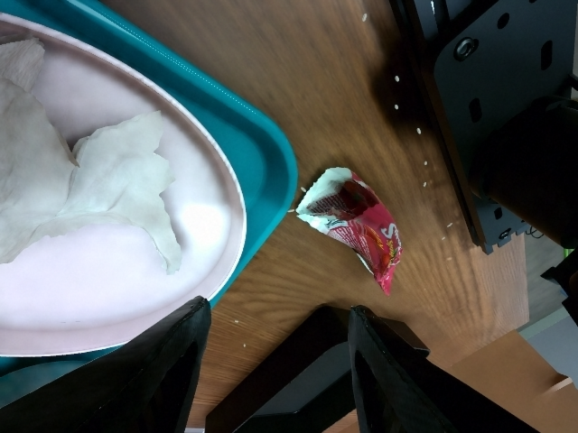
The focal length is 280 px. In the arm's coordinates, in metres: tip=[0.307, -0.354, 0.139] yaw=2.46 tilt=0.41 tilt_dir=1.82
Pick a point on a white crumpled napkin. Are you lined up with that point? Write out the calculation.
White crumpled napkin: pixel (100, 162)
Going straight down, the gripper lands at: (243, 201)
Offset right in the image ≈ -0.058 m
Offset up in the image ≈ 0.027 m
Image right, in the arm's axes = (cos(yaw), sin(yaw)) = (cos(2.46), sin(2.46)) = (-0.777, 0.630)
Image up, in the arm's axes = (-sin(yaw), cos(yaw)) = (-0.630, -0.777)
Move = offset right × image right + offset up × image up = -0.058 × (-0.777, 0.630) + 0.027 × (-0.630, -0.777) = (0.028, -0.058) m
New position = tip + move = (0.307, -0.354) + (0.028, -0.058) = (0.335, -0.412) m
Distance to move = √(0.028² + (-0.058)²) = 0.064 m
Lined up (within 0.02 m)? 0.064 ≥ 0.02, so no
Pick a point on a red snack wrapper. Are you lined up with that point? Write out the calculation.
Red snack wrapper: pixel (328, 207)
Going straight down, the gripper lands at: (243, 201)
Offset right in the image ≈ 0.065 m
Offset up in the image ≈ -0.037 m
Image right, in the arm's axes = (cos(yaw), sin(yaw)) = (cos(2.46), sin(2.46)) = (-0.777, 0.630)
Image up, in the arm's axes = (-sin(yaw), cos(yaw)) = (-0.630, -0.777)
Move = offset right × image right + offset up × image up = 0.065 × (-0.777, 0.630) + (-0.037) × (-0.630, -0.777) = (-0.027, 0.070) m
New position = tip + move = (0.307, -0.354) + (-0.027, 0.070) = (0.280, -0.284) m
Distance to move = √((-0.027)² + 0.070²) = 0.075 m
Lined up (within 0.02 m)? 0.075 ≥ 0.02, so no
